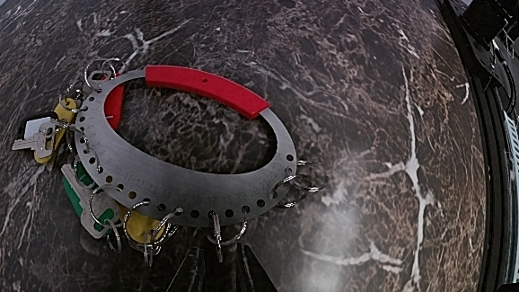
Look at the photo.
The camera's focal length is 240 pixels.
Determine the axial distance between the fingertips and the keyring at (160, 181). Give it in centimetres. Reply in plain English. Only counting the approach direction, the keyring at (160, 181) is forward of the fingertip plane by 2.8 cm.
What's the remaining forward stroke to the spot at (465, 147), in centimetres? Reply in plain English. Only counting the approach direction, the spot at (465, 147) is forward of the fingertip plane by 4.9 cm.
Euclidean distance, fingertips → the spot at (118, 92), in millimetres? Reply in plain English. The separation between the fingertips and the spot at (118, 92) measures 118 mm.
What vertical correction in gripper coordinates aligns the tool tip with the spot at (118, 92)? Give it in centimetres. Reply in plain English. The gripper's vertical error to the spot at (118, 92), expressed in its own frame, is 5.4 cm up.
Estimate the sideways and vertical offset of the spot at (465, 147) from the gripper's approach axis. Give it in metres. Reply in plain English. Aligning the claw with the spot at (465, 147) in gripper coordinates takes 0.224 m right and 0.019 m up.
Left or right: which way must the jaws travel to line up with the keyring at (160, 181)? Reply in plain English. In this image, the keyring at (160, 181) sits on the gripper's left.
